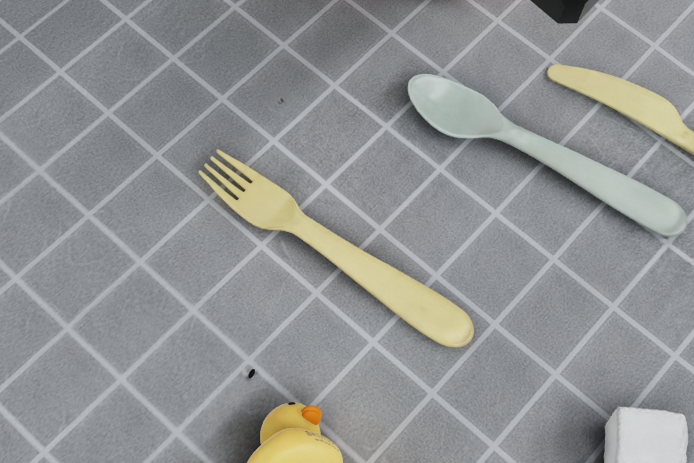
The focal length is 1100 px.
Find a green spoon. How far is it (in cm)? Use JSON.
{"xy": [461, 110], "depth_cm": 59.6}
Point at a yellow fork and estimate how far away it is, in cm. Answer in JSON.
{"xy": [398, 286], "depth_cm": 54.6}
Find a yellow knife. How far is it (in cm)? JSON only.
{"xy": [665, 115], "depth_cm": 59.8}
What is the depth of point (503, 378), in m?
0.53
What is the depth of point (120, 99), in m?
0.59
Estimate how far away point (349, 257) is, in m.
0.55
